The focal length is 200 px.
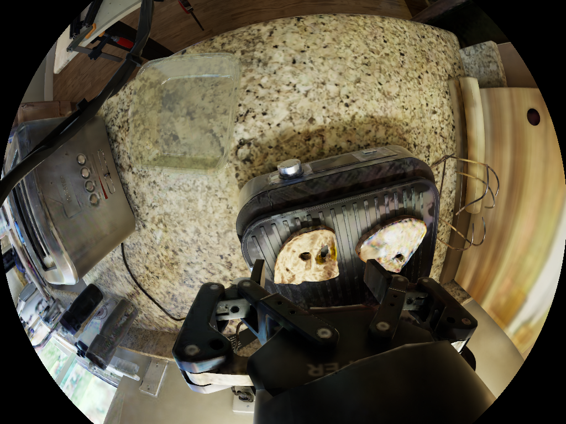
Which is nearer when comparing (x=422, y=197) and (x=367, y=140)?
(x=422, y=197)

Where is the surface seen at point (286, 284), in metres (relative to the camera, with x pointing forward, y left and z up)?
(0.266, -0.004, -0.103)

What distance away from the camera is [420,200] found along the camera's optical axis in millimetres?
221

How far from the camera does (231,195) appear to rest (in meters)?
0.31

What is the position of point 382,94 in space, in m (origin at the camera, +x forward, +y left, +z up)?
(0.245, -0.159, 0.188)

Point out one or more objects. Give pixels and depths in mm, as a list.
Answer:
- dark grey bottle (107, 341): 277 mm
- translucent container (200, 132): 262 mm

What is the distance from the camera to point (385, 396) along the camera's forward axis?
2.1 cm

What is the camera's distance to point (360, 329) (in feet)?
0.23

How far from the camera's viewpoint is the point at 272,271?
25.8 cm

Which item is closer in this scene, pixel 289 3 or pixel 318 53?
pixel 318 53

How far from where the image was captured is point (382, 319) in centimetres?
6.8

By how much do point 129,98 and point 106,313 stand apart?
592 mm

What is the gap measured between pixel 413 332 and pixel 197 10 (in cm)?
171.9

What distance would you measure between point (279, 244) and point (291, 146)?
0.472ft

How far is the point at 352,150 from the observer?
282 millimetres

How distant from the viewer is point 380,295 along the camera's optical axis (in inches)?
4.73

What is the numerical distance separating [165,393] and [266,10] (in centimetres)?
184.2

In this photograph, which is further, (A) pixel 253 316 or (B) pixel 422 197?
(B) pixel 422 197
